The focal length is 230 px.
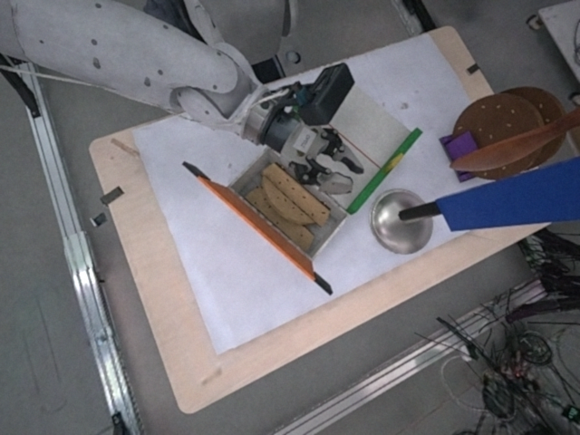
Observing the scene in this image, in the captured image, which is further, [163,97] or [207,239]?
[207,239]

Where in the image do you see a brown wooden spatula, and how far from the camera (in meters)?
(506, 151), 0.293 meters

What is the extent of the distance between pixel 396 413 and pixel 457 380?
0.33 m

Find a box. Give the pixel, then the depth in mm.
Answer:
(242,185), 487 mm

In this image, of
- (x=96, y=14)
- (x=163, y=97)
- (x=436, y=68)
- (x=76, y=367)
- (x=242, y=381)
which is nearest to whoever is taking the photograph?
(x=96, y=14)

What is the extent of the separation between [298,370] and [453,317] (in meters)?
0.80

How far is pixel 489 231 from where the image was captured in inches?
22.38

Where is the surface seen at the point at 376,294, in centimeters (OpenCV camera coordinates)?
(19.1, 17.1, 51.6)

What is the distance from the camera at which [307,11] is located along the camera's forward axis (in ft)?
4.58

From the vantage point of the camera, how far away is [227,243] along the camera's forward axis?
484 mm

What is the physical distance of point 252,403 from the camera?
3.300 ft

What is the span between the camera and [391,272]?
1.732 feet

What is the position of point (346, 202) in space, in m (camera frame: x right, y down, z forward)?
(0.107, -0.028, 0.442)

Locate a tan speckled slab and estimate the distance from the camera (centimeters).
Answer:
(289, 189), 48.3 centimeters

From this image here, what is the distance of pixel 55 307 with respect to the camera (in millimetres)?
1000

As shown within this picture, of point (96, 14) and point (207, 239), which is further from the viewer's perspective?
point (207, 239)

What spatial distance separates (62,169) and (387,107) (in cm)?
137.0

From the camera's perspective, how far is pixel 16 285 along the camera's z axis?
1001 mm

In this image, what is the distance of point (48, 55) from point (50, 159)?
117.3cm

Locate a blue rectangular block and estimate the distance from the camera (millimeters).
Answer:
[561,193], 199 millimeters

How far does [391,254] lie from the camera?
1.685ft
